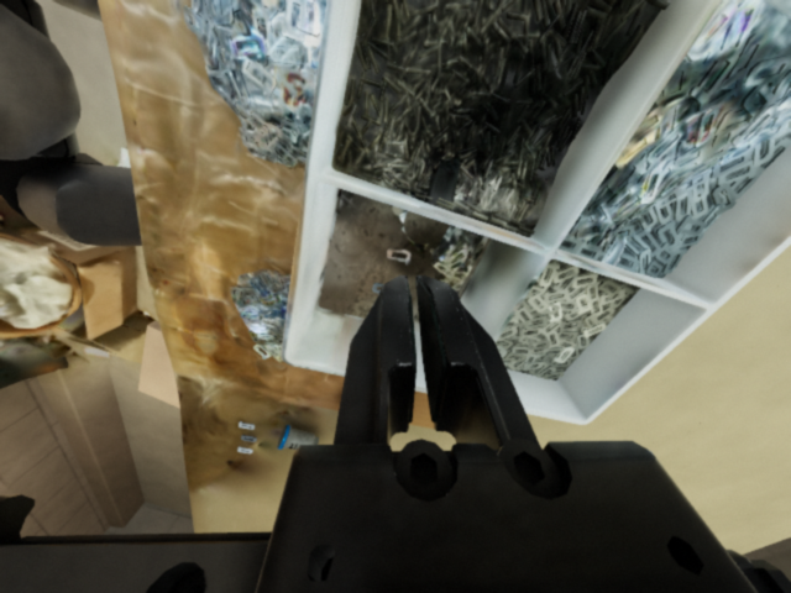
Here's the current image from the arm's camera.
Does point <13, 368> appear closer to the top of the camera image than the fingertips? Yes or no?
No
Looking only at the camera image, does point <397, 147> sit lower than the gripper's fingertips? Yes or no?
No
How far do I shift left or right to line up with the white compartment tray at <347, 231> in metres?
Left by 0.029 m
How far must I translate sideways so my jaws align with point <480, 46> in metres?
Right by 0.017 m
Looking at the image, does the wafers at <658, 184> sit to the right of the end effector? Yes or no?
Yes
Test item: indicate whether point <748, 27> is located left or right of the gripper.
Right
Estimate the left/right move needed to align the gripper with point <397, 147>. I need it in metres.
Left by 0.006 m
